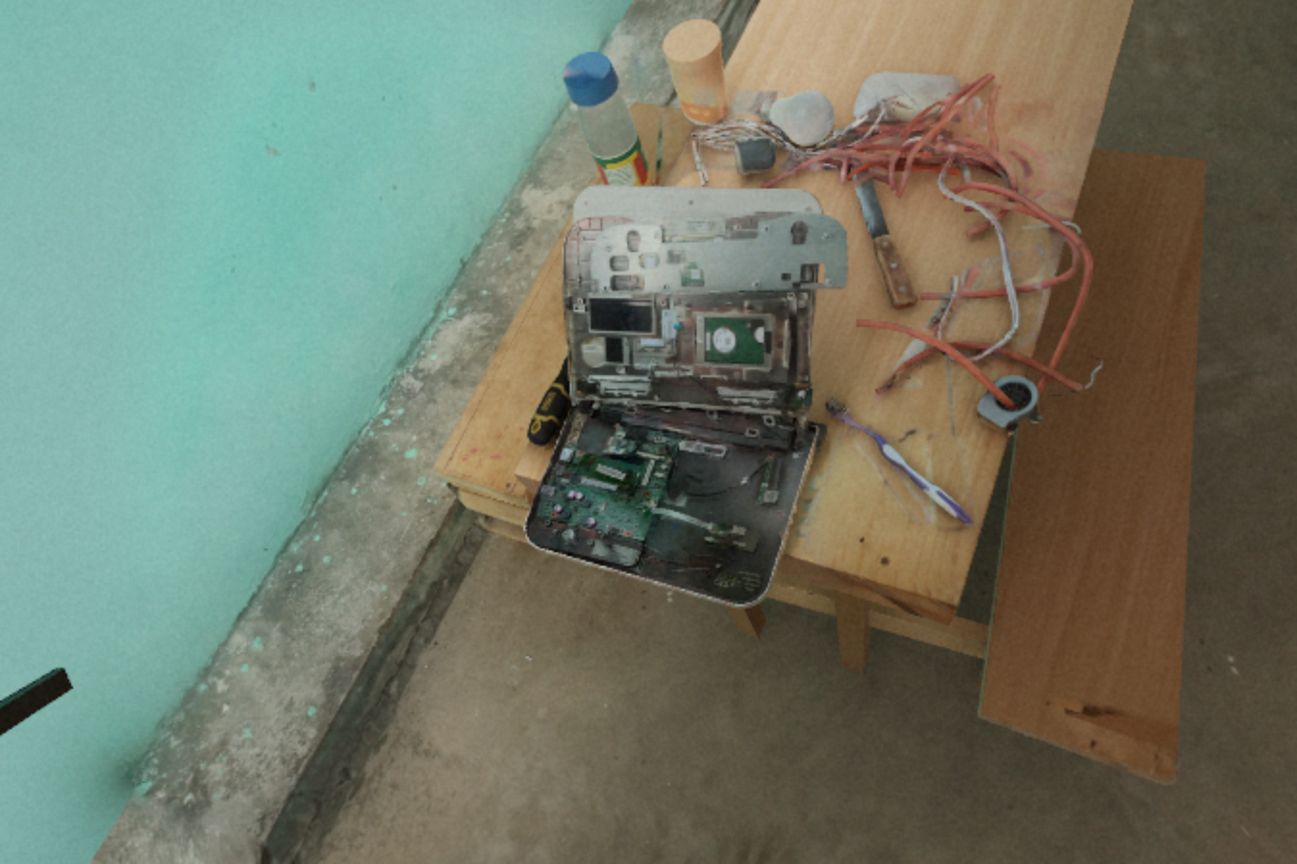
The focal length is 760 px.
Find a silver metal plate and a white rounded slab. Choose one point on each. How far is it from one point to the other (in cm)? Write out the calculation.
Silver metal plate: at (757, 256), depth: about 69.9 cm
White rounded slab: at (916, 87), depth: about 90.9 cm
Difference across the image: about 35.4 cm
Depth difference = 90.9 - 69.9 = 21.0 cm
Total distance = sqrt(difference across the image^2 + depth difference^2) = sqrt(35.4^2 + 21.0^2) = 41.2 cm
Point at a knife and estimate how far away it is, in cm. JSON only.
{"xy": [903, 291], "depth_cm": 81.0}
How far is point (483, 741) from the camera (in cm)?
151.4
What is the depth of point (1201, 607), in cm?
130.2
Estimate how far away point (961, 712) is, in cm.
132.9
